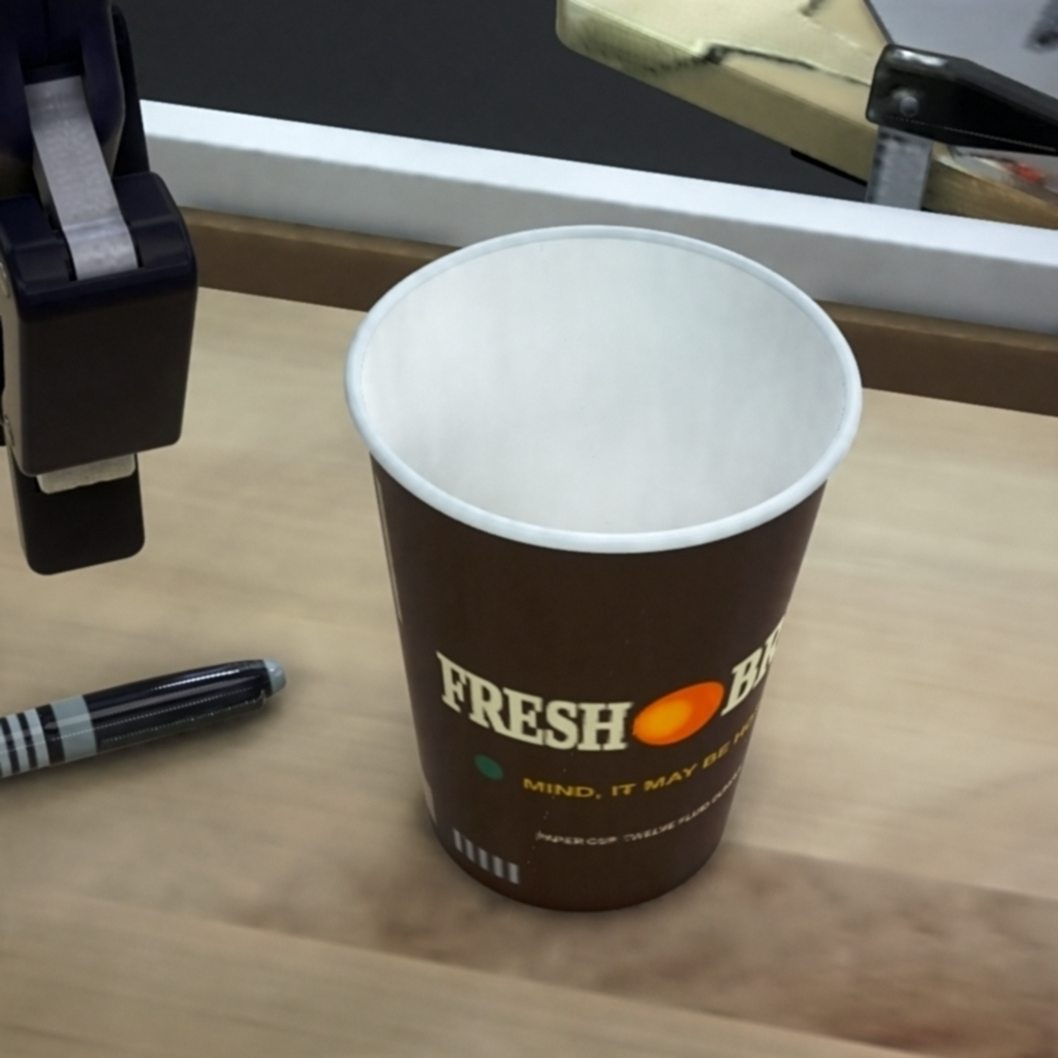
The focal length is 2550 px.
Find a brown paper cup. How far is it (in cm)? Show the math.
Pixel: (566, 709)
Opposite edges: (570, 226), (699, 870)
Size in pixels = √((699 - 570)² + (870 - 226)²) = 657 px
Physical size ≈ 12.5 cm
Depth = focal length · physical size / size in pixels = 2550 · 12.5 / 657 = 48.5 cm
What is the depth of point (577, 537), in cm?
40.7
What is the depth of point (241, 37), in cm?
241.7
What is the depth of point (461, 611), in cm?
43.4
